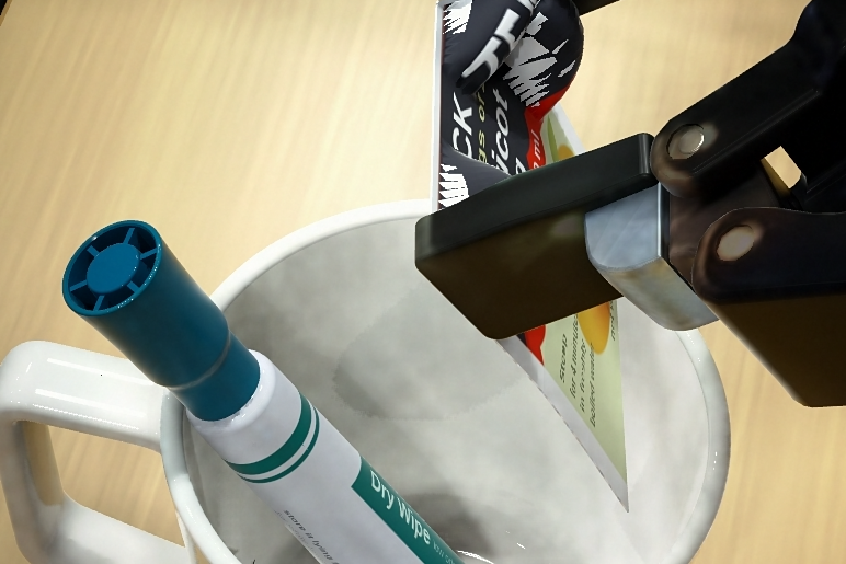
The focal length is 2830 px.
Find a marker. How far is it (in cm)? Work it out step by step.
Location: (275, 418)
Endpoints: (285, 525), (359, 453)
Apparent span = √((359 - 285)² + (525 - 453)²) = 103 px
Actual span ≈ 1.8 cm
Distance from the camera = focal length · actual span / apparent span = 2830 · 1.8 / 103 = 49.5 cm
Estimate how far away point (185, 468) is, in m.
0.461
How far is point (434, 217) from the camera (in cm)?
38.1
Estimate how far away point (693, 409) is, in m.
0.485
